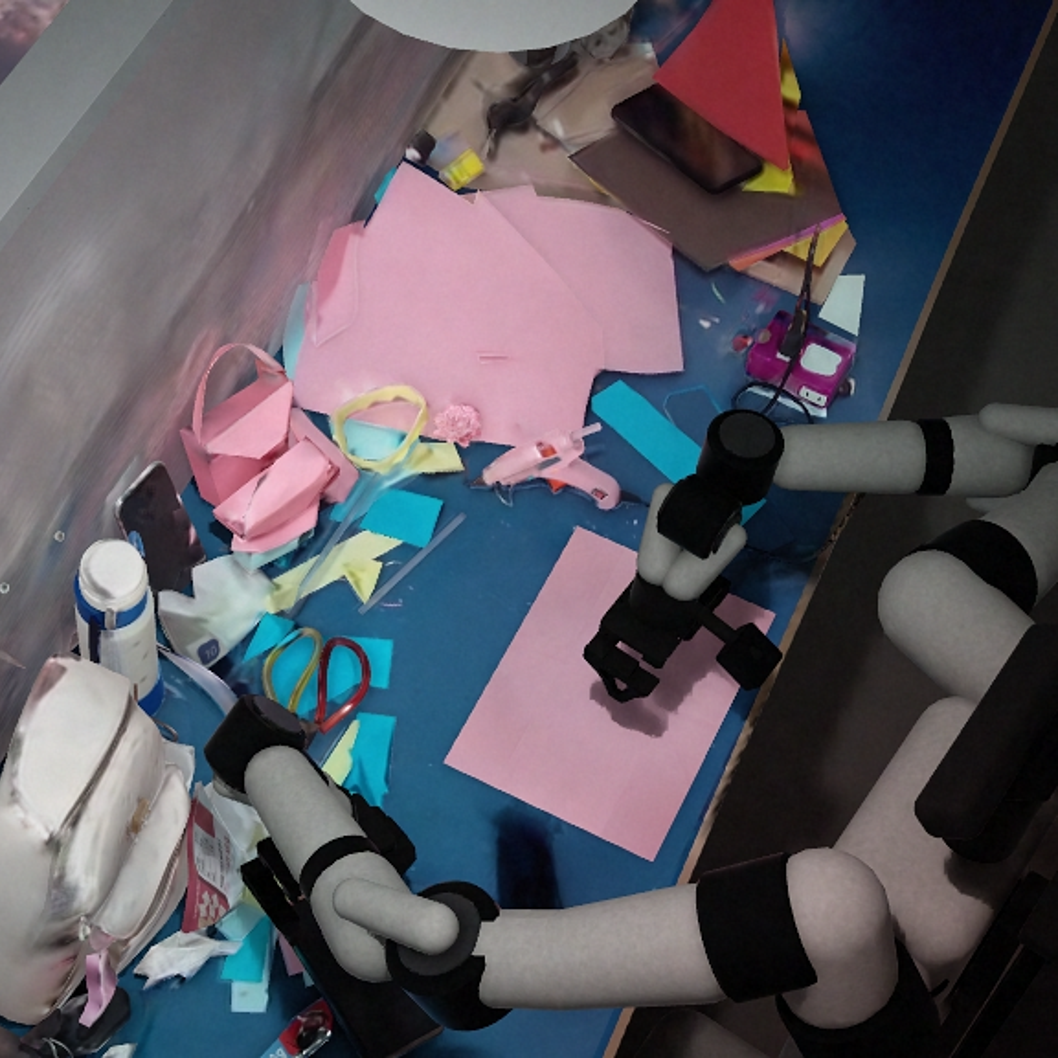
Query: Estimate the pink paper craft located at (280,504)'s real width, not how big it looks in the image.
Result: 0.12 m
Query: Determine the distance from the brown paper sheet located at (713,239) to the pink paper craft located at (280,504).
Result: 0.62 m
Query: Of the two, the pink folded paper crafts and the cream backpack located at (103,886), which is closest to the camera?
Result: the cream backpack
